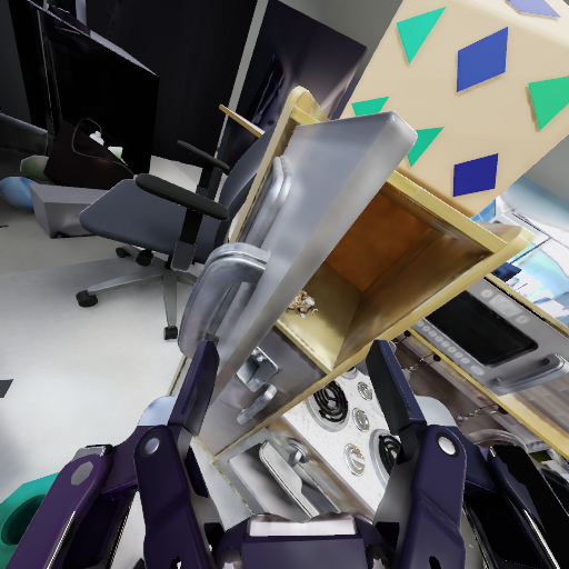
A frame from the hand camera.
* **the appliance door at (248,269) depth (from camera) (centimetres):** 9.7
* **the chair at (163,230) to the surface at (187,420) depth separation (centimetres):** 68.6
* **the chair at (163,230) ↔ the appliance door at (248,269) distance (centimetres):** 83.4
